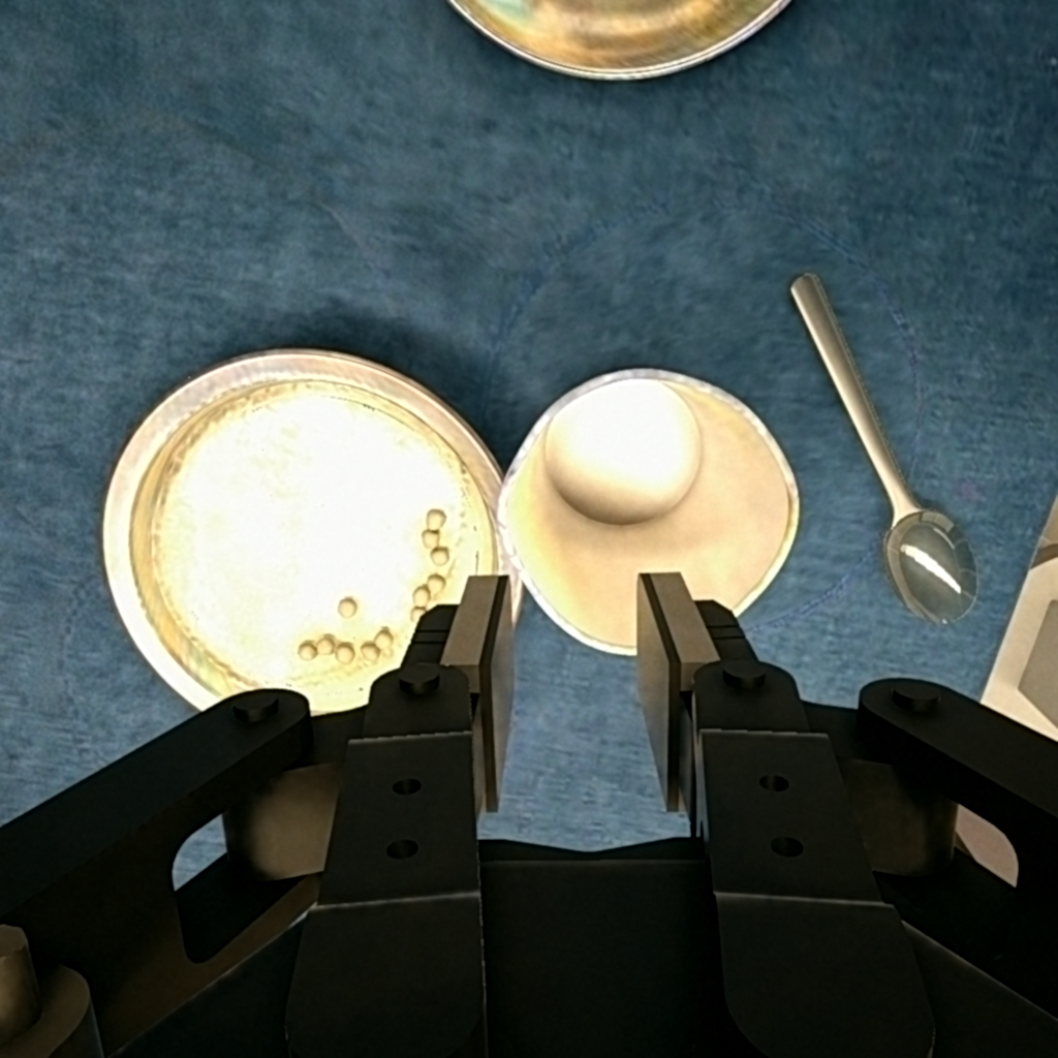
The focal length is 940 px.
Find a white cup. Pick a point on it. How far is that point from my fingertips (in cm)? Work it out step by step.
Where the fingertips would meet: pixel (575, 644), depth ≈ 15.2 cm
White cup: pixel (657, 497), depth ≈ 32.7 cm
Forward = object depth - fingertip depth = 32.7 - 15.2 = 17.5 cm
Right of the fingertips ≈ 3.7 cm
Down from the fingertips ≈ -3.0 cm
Total distance = √(forward² + right² + down²) = √(17.5² + 3.7² + (-3.0)²) = 18.1 cm
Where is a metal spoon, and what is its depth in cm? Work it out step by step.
Pixel: (925, 568)
Opposite edges: (790, 284), (957, 618)
Size in the image = √((957 - 790)² + (618 - 284)²) = 373 px
Real size ≈ 13.3 cm
Distance from the camera = focal length · real size / size in the image = 940 · 13.3 / 373 = 33.5 cm
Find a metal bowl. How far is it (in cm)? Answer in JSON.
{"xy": [158, 467], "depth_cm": 30.2}
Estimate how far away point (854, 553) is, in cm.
33.7
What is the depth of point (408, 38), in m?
0.290
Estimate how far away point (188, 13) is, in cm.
28.9
